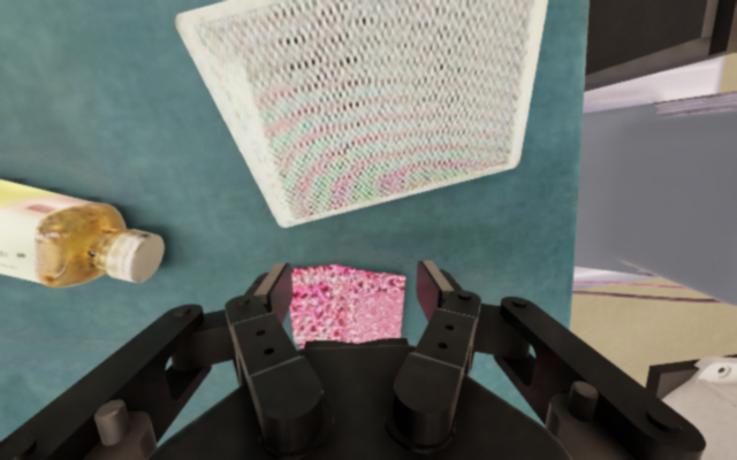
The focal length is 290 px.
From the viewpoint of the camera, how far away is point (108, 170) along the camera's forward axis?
250 millimetres

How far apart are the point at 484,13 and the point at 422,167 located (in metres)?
0.10

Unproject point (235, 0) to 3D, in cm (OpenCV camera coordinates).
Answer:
(-6.6, -11.4, 14.2)

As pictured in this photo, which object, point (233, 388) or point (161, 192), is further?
point (233, 388)

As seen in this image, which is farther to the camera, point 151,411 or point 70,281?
point 70,281

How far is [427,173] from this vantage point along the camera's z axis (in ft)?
0.72

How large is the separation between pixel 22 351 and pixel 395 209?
1.323 feet

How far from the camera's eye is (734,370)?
329 millimetres

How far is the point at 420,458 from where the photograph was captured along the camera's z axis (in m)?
0.05

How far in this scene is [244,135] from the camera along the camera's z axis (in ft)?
0.60

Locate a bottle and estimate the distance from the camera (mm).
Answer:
(32, 216), 202 mm

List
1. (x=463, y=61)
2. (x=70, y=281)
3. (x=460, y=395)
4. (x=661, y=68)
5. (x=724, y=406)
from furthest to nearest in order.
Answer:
(x=661, y=68), (x=724, y=406), (x=70, y=281), (x=463, y=61), (x=460, y=395)

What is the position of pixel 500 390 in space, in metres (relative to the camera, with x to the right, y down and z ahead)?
(0.155, 0.189, 0.337)

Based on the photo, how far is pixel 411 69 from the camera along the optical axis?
17.3cm

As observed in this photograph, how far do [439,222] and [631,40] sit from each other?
0.960ft

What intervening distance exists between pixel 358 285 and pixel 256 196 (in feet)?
0.42

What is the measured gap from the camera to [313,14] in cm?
15.0

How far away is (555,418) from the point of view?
6.9cm
